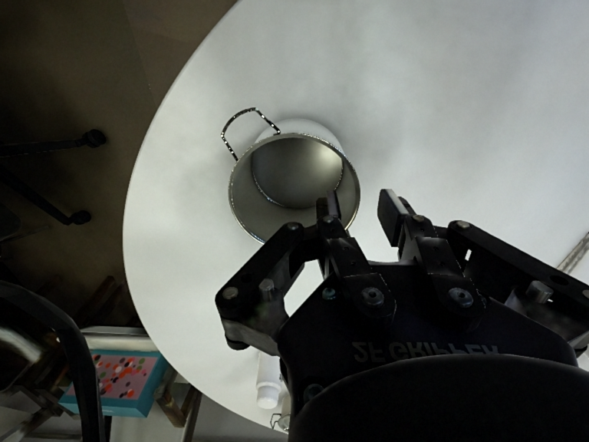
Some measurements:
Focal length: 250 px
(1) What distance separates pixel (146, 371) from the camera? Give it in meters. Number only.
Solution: 0.875
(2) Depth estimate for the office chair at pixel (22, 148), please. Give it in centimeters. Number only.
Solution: 86.8
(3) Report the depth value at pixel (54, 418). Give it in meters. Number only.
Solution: 1.273
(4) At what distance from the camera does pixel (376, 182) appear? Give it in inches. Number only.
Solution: 9.5
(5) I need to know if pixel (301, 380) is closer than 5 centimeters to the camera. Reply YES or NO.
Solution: NO
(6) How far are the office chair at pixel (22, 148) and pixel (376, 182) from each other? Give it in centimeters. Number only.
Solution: 122.3
